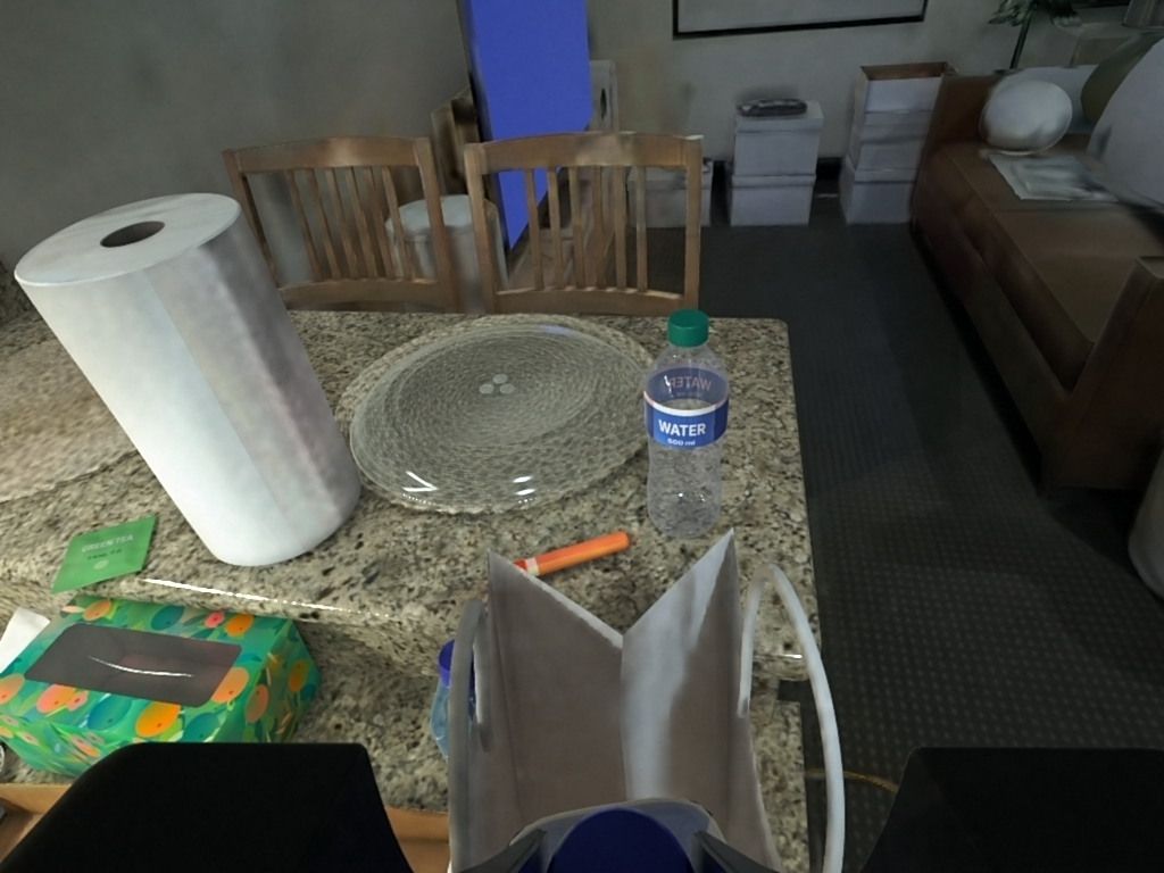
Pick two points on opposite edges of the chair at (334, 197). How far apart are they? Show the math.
Actual span ≈ 36.2 cm
Edge pixels: (325, 136), (351, 302)
Span in pixels = √((351 - 325)² + (302 - 136)²) = 168 px
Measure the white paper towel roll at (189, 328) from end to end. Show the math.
Actual span ≈ 30.6 cm
Edge pixels: (105, 211), (334, 531)
Span in pixels = √((334 - 105)² + (531 - 211)²) = 393 px
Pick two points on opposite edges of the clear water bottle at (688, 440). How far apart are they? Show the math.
Actual span ≈ 5.9 cm
Edge pixels: (647, 440), (724, 440)
Span in pixels = 724 - 647 = 77 px
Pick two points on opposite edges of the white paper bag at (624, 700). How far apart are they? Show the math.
Actual span ≈ 8.4 cm
Edge pixels: (447, 700), (831, 700)
Span in pixels = 831 - 447 = 384 px
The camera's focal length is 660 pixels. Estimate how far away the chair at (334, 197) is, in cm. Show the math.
Depth = focal length · actual span / span in pixels = 660 · 36.2 / 168 = 142.2 cm
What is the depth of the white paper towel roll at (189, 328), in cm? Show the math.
Depth = focal length · actual span / span in pixels = 660 · 30.6 / 393 = 51.4 cm
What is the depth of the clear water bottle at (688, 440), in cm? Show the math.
Depth = focal length · actual span / span in pixels = 660 · 5.9 / 77 = 50.6 cm
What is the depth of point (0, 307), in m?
1.02
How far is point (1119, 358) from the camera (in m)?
1.52
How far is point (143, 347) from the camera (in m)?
0.45
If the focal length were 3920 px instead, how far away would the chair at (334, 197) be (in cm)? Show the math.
Depth = focal length · actual span / span in pixels = 3920 · 36.2 / 168 = 844.7 cm
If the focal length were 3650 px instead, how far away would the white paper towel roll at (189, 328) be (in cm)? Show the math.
Depth = focal length · actual span / span in pixels = 3650 · 30.6 / 393 = 284.2 cm
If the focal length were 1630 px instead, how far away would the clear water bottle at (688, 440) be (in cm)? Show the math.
Depth = focal length · actual span / span in pixels = 1630 · 5.9 / 77 = 124.9 cm
